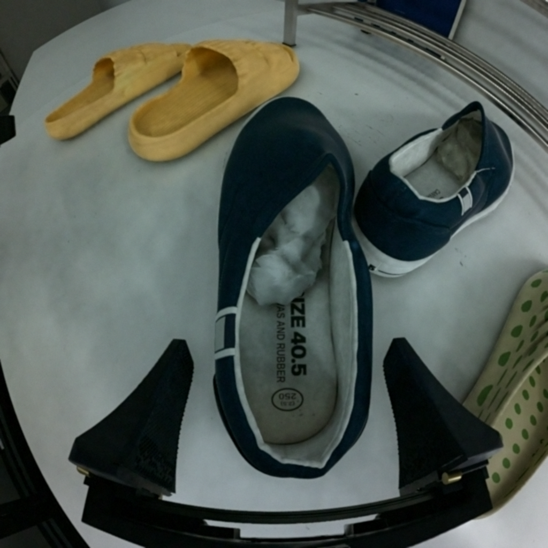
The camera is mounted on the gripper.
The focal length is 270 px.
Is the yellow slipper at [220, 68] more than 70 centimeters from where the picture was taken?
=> No
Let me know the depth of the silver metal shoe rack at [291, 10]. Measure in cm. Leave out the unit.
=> 26.3
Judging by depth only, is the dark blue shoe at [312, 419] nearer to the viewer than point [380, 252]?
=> Yes
